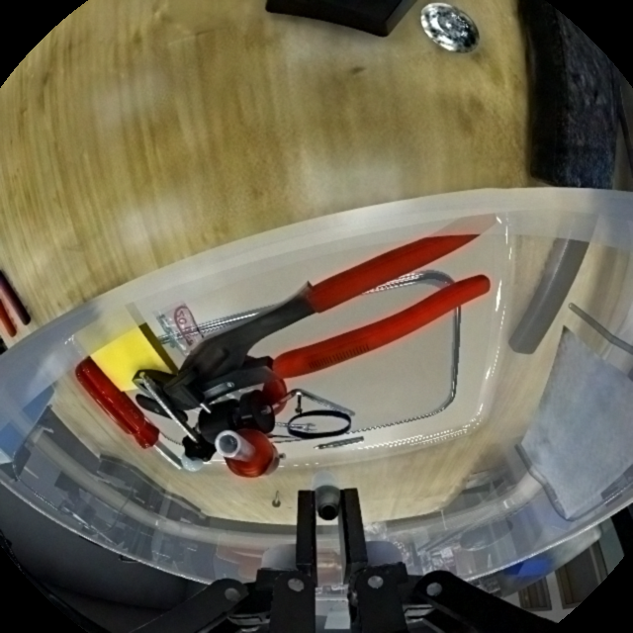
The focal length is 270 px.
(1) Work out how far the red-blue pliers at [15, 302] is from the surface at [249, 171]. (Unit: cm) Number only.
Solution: 26.6
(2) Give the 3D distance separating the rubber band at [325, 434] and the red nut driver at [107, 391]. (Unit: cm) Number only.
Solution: 18.7
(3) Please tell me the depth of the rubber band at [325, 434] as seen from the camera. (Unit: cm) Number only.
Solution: 20.3
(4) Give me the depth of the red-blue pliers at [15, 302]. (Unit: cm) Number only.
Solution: 14.0
